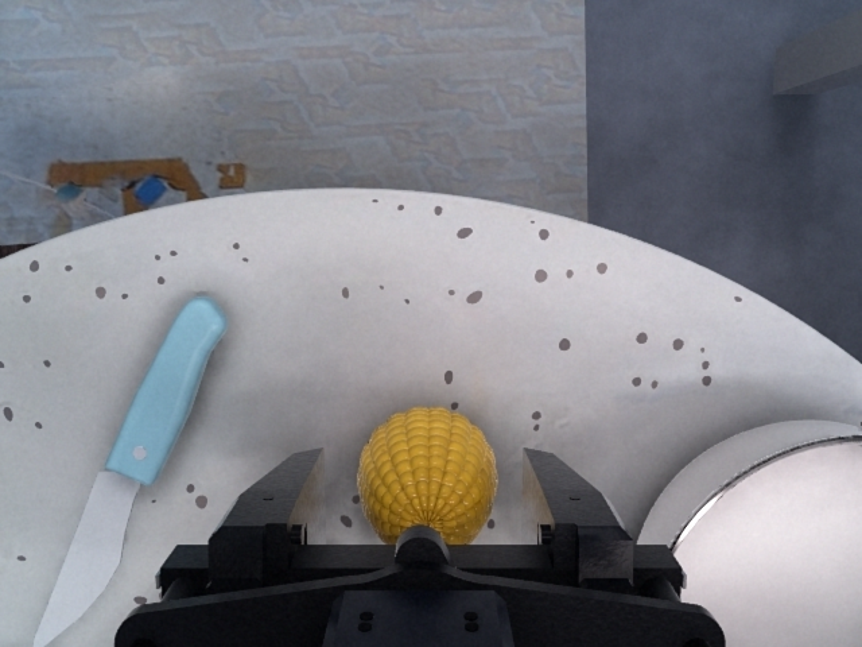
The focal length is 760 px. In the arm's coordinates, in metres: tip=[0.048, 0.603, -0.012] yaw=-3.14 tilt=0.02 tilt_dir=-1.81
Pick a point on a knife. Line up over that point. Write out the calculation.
Knife: at (127, 467)
Where the gripper would land: (423, 476)
Offset right in the picture ~ -0.078 m
Offset up in the picture ~ 0.006 m
Picture right, in the arm's axes = (cos(yaw), sin(yaw)) = (cos(-3.14), sin(-3.14)) = (-1.000, -0.002)
Picture up, in the arm's axes = (-sin(yaw), cos(yaw)) = (0.002, -1.000)
Move = offset right * picture right + offset up * picture up = -0.078 * (-1.000, -0.002) + 0.006 * (0.002, -1.000) = (0.078, -0.006) m
Target = tip + move = (0.048, 0.603) + (0.078, -0.006) = (0.126, 0.597) m
Distance to move = sqrt(0.078**2 + (-0.006)**2) = 0.078 m
Lined up before the move (within 0.02 m)? 0.078 >= 0.02, so no
